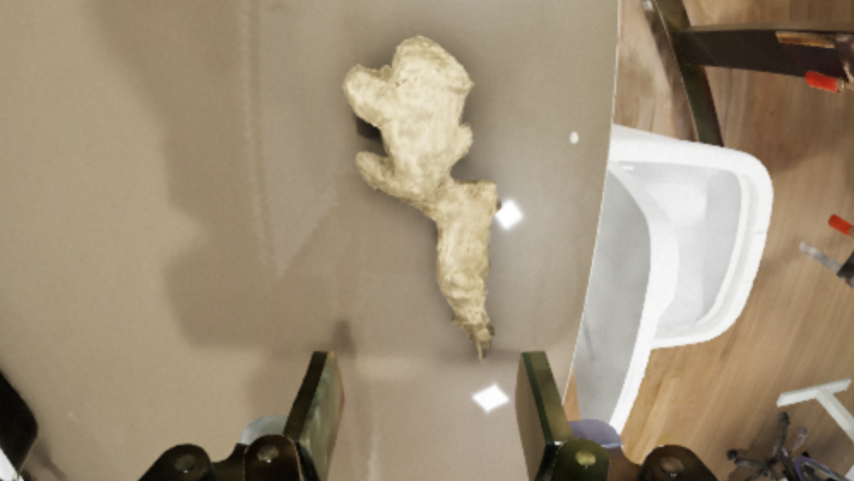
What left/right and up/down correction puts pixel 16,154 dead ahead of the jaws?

21.9 cm to the left and 7.2 cm up

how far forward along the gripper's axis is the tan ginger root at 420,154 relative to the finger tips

2.8 cm

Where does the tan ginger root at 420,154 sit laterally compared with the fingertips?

0.3 cm to the left

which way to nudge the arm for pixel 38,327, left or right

left

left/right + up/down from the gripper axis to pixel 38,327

25.1 cm to the left and 3.6 cm down

